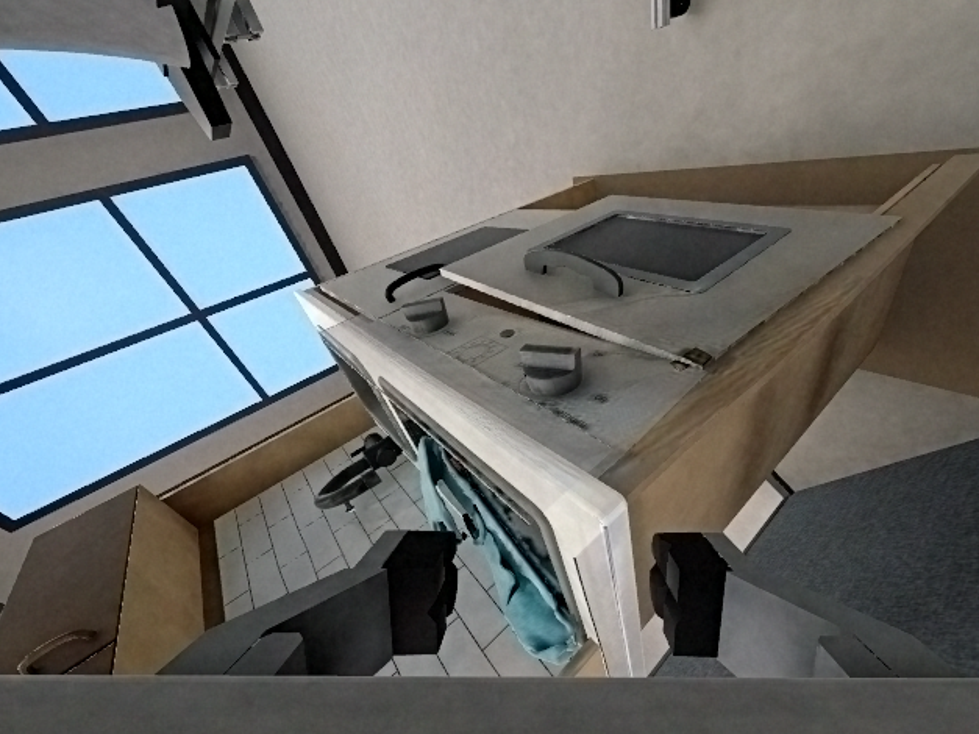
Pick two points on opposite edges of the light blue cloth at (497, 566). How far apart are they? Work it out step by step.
Real size ≈ 19.5 cm
Endpoints: (418, 462), (568, 660)
Apparent size = sqrt((568 - 418)^2 + (660 - 462)^2) = 248 px
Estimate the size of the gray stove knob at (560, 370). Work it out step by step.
Real size ≈ 3.9 cm
Endpoints: (523, 370), (582, 370)
Apparent size = 582 - 523 = 59 px
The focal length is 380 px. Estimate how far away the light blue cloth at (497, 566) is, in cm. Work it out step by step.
Depth = focal length * real size / apparent size = 380 * 19.5 / 248 = 29.9 cm
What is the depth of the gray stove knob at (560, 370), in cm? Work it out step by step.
Depth = focal length * real size / apparent size = 380 * 3.9 / 59 = 25.1 cm
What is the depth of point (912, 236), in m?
0.331
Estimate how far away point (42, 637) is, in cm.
37.5
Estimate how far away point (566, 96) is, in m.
0.832
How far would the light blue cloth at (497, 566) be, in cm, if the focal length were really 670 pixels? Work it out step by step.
Depth = focal length * real size / apparent size = 670 * 19.5 / 248 = 52.7 cm
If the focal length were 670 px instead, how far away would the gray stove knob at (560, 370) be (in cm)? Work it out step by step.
Depth = focal length * real size / apparent size = 670 * 3.9 / 59 = 44.3 cm
